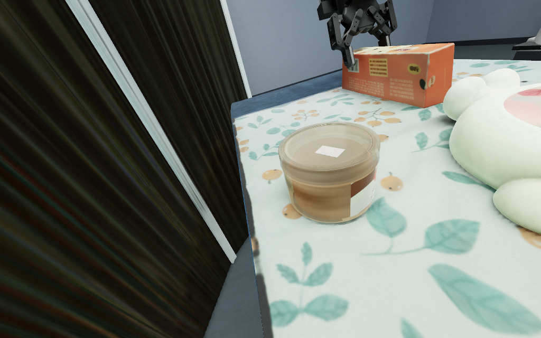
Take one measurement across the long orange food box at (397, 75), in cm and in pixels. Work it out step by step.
Real size ~ 21.7 cm
Endpoints: (342, 75), (452, 75)
Apparent size = 452 - 342 = 110 px
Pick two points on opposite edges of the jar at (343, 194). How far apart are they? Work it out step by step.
Real size ~ 7.4 cm
Endpoints: (289, 198), (373, 193)
Apparent size = sqrt((373 - 289)**2 + (198 - 193)**2) = 84 px
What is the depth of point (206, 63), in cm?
68.6
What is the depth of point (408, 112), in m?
0.31
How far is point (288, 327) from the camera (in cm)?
11.7
